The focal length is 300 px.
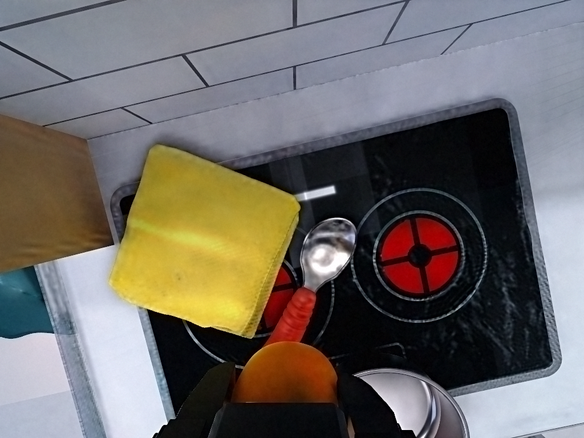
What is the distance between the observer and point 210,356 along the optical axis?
208mm

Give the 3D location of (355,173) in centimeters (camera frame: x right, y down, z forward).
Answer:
(4.2, -3.0, 19.9)

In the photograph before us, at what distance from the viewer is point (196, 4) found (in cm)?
10.1

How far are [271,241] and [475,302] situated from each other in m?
0.144

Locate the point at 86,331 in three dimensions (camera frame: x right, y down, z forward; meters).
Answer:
(-0.145, 0.079, 0.212)

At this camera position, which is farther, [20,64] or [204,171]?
[204,171]

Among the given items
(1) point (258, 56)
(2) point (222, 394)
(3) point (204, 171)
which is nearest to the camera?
(2) point (222, 394)

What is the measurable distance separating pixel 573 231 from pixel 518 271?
4.7 cm

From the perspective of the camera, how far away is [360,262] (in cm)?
20.3

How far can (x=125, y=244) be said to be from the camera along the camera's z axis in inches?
7.75

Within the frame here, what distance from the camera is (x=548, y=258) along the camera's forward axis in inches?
8.09

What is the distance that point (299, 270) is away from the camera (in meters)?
0.204

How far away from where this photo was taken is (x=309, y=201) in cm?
20.1

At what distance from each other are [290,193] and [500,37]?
16.5 centimetres

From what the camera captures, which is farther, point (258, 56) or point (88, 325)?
point (88, 325)

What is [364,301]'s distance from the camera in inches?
8.05

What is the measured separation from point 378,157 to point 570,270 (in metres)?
0.153
